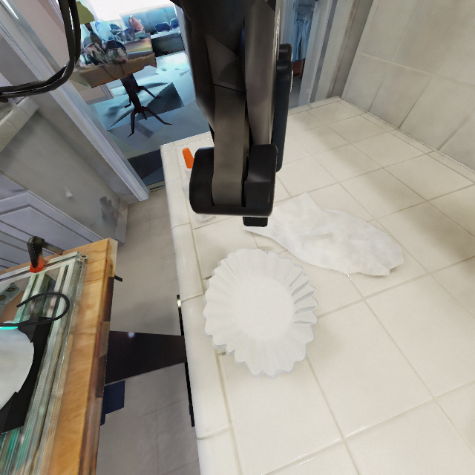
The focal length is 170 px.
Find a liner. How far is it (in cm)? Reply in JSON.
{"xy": [243, 316], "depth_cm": 24.3}
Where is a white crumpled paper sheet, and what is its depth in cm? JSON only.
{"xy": [370, 245], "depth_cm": 27.7}
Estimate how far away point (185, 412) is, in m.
0.879
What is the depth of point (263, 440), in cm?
18.4
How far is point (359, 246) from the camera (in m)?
0.279
